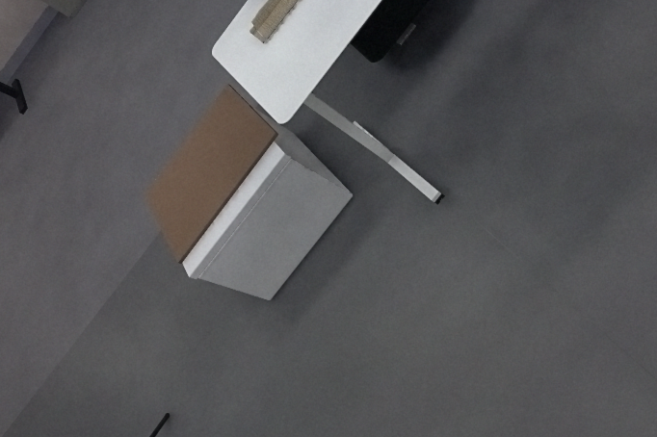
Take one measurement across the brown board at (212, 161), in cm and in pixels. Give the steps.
Actual span ~ 62.0 cm
Endpoints: (161, 230), (253, 108)
Apparent span = sqrt((253 - 161)**2 + (230 - 108)**2) = 153 px
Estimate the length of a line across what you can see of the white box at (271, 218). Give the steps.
Actual span ~ 66.6 cm
Endpoints: (239, 290), (305, 145)
Apparent span = sqrt((305 - 239)**2 + (290 - 145)**2) = 159 px
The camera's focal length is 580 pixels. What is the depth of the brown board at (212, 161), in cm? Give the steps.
Distance = focal length * actual span / apparent span = 580 * 62.0 / 153 = 235.0 cm
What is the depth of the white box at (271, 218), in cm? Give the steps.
Distance = focal length * actual span / apparent span = 580 * 66.6 / 159 = 242.9 cm
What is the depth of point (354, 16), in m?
1.60
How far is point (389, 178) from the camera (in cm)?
235.7
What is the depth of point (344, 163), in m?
2.54
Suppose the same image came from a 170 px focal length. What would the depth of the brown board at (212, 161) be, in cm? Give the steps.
Distance = focal length * actual span / apparent span = 170 * 62.0 / 153 = 68.9 cm
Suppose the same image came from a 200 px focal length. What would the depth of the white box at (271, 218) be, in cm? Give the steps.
Distance = focal length * actual span / apparent span = 200 * 66.6 / 159 = 83.8 cm
